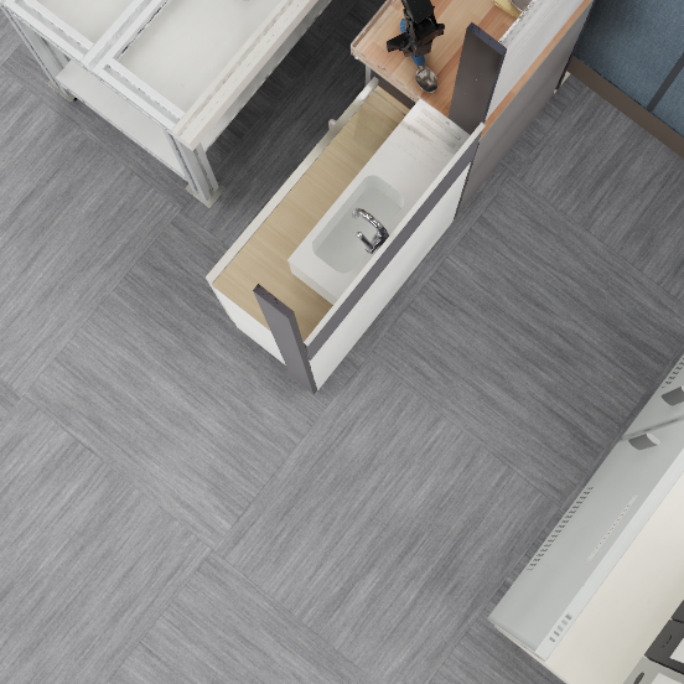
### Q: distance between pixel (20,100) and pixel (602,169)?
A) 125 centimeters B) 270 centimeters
A) 125 centimeters

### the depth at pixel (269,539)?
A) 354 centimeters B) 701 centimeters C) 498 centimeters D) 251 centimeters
D) 251 centimeters

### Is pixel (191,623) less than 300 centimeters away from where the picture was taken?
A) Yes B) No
A) Yes

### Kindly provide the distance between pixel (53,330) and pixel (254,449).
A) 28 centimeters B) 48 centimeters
B) 48 centimeters

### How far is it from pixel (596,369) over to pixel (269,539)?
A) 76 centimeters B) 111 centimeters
A) 76 centimeters

